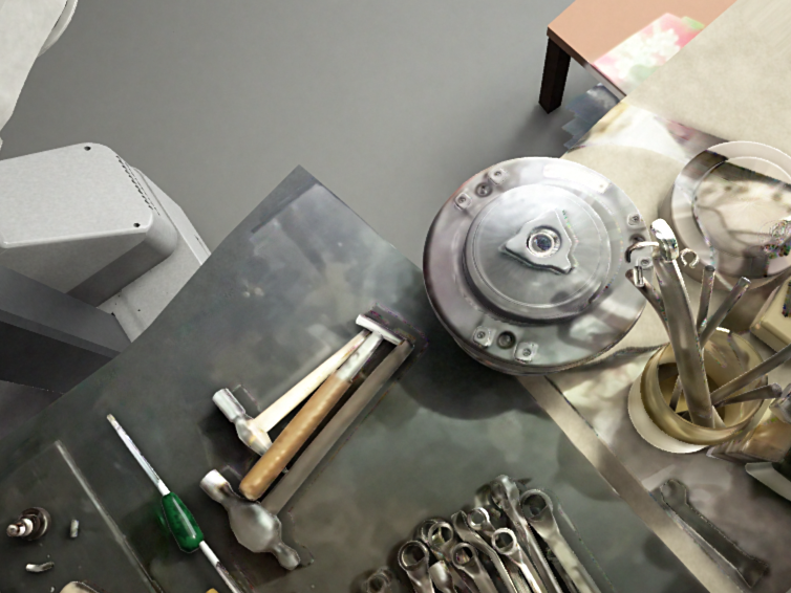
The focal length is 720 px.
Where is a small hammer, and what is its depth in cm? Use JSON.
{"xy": [287, 443], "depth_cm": 66.9}
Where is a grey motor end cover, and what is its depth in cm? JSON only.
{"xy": [528, 251], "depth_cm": 61.1}
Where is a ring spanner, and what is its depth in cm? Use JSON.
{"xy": [520, 525], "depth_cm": 65.0}
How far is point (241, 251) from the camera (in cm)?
75.4
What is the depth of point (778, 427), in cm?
61.2
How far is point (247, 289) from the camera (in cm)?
74.1
